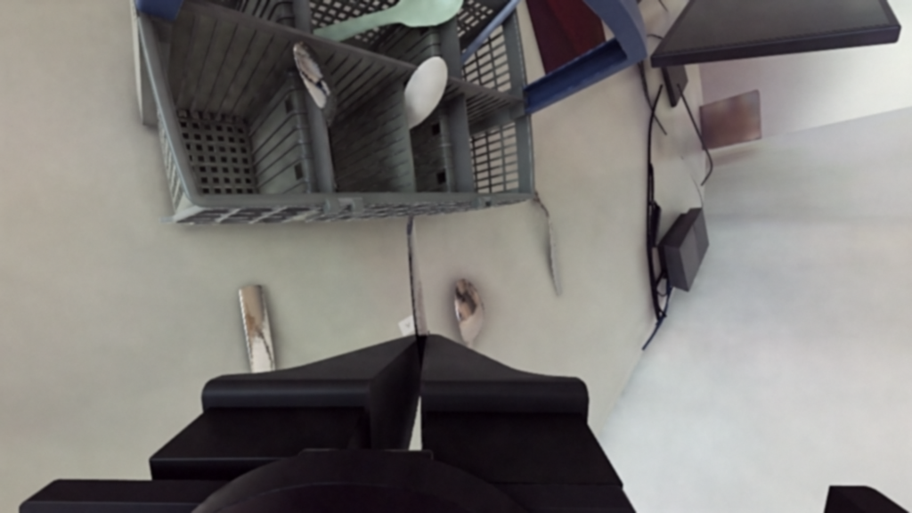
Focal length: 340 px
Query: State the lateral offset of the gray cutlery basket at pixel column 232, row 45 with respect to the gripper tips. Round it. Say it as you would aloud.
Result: left nine centimetres
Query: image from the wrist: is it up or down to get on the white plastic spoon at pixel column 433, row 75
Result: up
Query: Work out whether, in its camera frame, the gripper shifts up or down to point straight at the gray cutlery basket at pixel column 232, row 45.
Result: up
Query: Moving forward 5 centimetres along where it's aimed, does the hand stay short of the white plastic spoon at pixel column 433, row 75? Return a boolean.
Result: true
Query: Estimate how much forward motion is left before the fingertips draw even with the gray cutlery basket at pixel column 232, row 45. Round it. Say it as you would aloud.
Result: three centimetres
